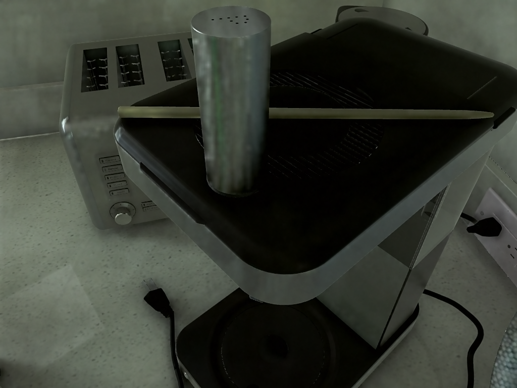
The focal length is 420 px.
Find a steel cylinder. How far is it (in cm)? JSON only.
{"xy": [234, 59], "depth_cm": 16.0}
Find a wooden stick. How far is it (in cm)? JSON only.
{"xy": [312, 113], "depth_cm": 25.7}
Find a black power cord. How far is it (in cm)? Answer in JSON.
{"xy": [152, 299], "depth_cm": 53.3}
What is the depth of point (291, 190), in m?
0.215
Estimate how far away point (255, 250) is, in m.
0.192
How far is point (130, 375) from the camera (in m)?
0.488
